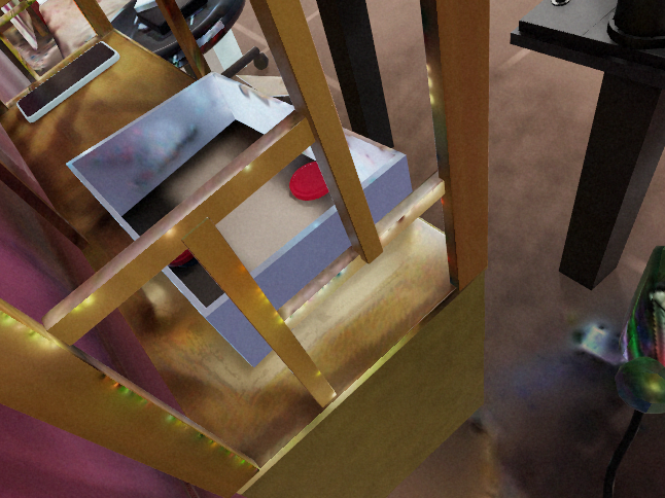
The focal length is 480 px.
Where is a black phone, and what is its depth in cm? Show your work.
Location: (98, 64)
Endpoints: (22, 113), (112, 48)
Span in pixels = √((112 − 22)² + (113 − 48)²) = 111 px
Real span ≈ 17.4 cm
Depth = focal length × real span / span in pixels = 480 × 17.4 / 111 = 75.2 cm
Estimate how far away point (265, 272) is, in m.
0.322
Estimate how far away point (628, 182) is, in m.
0.511
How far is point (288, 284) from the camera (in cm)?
34.6
